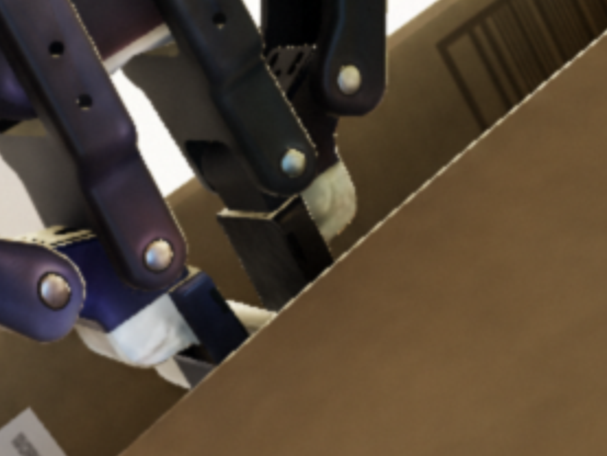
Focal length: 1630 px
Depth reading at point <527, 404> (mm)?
211mm
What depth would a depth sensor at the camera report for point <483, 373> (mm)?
218mm
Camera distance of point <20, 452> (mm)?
422mm
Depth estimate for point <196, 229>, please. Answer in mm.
445mm
